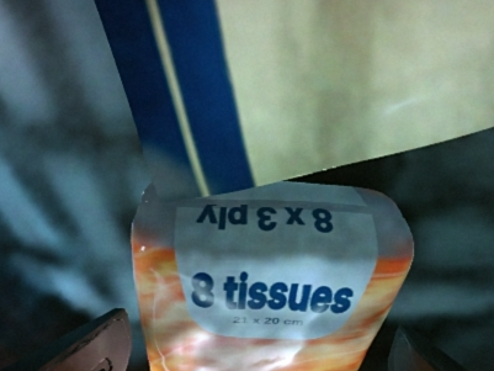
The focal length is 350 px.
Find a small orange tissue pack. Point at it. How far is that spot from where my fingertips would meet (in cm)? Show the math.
Where the fingertips would meet: pixel (261, 341), depth ≈ 9.5 cm
Small orange tissue pack: pixel (293, 298), depth ≈ 6.6 cm
Forward = object depth - fingertip depth = 6.6 - 9.5 = -2.9 cm
Right of the fingertips ≈ 0.7 cm
Down from the fingertips ≈ -1.7 cm
Distance = sqrt(forward^2 + right^2 + down^2) = sqrt((-2.9)^2 + 0.7^2 + (-1.7)^2) = 3.4 cm
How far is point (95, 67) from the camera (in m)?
0.07
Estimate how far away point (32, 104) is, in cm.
7.2
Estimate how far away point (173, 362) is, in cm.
7.8
